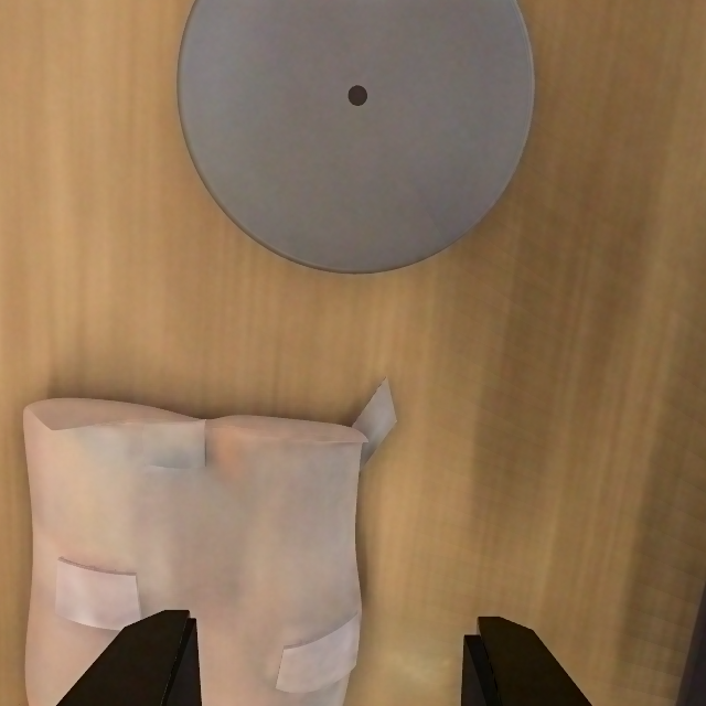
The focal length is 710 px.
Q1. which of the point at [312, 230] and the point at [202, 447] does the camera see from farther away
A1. The point at [202, 447]

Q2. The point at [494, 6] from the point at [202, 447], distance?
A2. Around 100 mm

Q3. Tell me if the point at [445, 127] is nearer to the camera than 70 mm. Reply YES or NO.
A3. NO

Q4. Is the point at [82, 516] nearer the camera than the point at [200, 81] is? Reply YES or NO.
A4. NO

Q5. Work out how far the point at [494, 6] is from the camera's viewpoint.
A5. Around 89 mm

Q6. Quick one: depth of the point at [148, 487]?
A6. Around 148 mm

